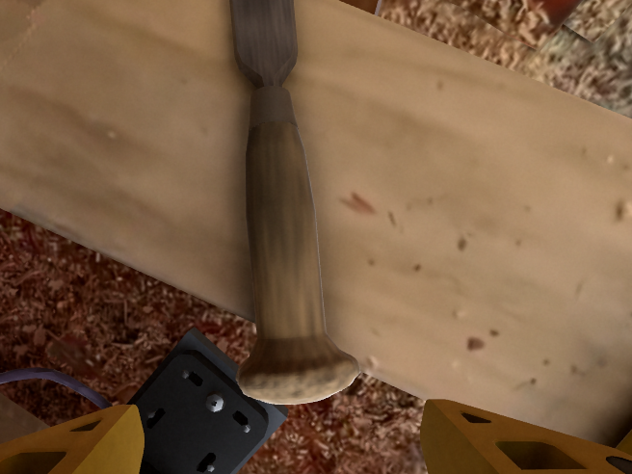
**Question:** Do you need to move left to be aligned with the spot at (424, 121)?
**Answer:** No.

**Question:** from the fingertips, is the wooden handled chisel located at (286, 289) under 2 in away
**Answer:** No.

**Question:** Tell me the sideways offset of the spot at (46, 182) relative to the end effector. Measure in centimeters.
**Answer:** 11.8 cm to the left.

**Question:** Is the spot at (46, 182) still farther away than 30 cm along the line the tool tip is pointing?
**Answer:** No.

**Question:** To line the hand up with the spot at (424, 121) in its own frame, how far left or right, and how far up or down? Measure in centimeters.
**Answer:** 6.9 cm to the right, 5.8 cm up.

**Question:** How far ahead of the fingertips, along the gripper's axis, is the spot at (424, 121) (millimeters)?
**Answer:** ~122 mm.

